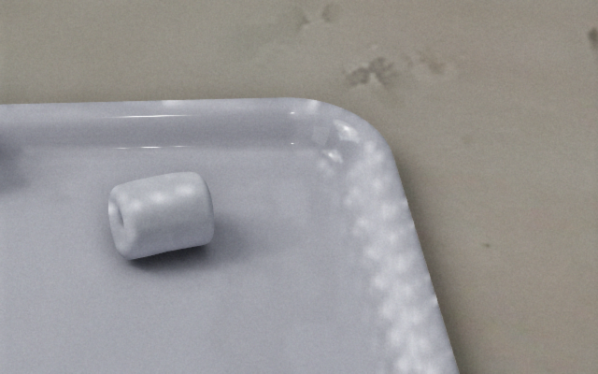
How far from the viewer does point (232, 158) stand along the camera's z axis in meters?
0.395

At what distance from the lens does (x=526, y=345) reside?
35.4 centimetres

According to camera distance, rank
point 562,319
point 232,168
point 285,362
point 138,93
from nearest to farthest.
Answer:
1. point 285,362
2. point 562,319
3. point 232,168
4. point 138,93

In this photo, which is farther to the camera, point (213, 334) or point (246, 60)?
point (246, 60)

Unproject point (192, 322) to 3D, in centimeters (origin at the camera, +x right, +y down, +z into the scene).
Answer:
(-2.6, 3.3, 34.5)

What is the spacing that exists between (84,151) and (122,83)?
0.041 m

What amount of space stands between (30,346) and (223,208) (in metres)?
0.070

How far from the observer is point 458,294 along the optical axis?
36.6 centimetres

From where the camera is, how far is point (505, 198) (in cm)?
39.7

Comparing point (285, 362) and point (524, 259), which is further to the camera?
point (524, 259)

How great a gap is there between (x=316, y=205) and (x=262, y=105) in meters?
0.036

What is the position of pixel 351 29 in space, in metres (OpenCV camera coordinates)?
(0.017, -0.051, 0.456)

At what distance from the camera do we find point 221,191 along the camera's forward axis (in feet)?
1.259

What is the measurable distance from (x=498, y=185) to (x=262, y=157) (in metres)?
0.068

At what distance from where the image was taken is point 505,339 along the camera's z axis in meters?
0.355

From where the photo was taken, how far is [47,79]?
0.423 metres

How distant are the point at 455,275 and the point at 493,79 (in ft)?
0.304

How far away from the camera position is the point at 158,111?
1.293 feet

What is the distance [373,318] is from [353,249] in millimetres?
25

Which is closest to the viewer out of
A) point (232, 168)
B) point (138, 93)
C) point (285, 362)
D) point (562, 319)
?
point (285, 362)

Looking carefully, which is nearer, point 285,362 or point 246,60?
point 285,362

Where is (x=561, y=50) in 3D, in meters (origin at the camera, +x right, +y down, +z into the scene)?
(0.086, -0.044, 0.456)

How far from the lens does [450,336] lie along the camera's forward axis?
0.354 meters
